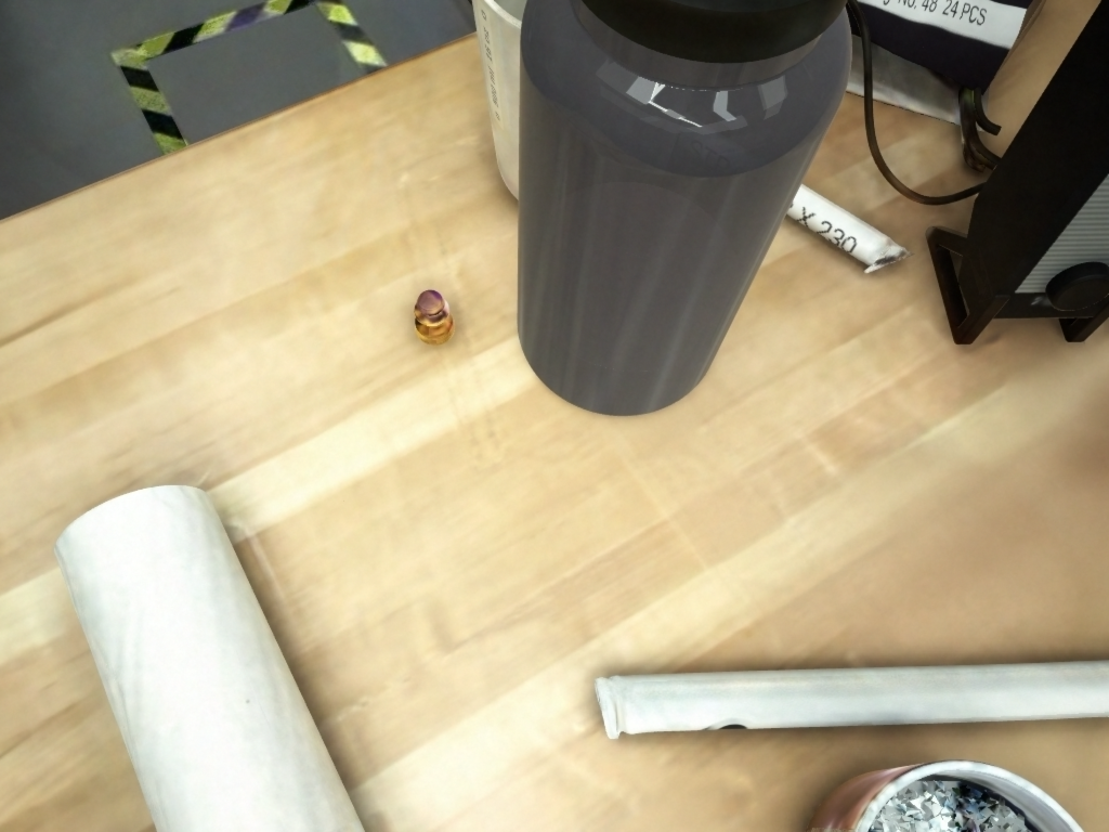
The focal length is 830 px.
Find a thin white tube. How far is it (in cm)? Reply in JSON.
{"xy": [729, 702], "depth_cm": 30.0}
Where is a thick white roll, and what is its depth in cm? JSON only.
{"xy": [240, 730], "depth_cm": 25.9}
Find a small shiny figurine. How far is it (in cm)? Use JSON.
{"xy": [429, 330], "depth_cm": 36.5}
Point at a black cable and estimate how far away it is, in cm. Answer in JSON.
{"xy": [865, 61], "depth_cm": 39.0}
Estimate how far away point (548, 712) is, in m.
0.311
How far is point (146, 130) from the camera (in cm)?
166.8
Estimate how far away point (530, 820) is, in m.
0.296
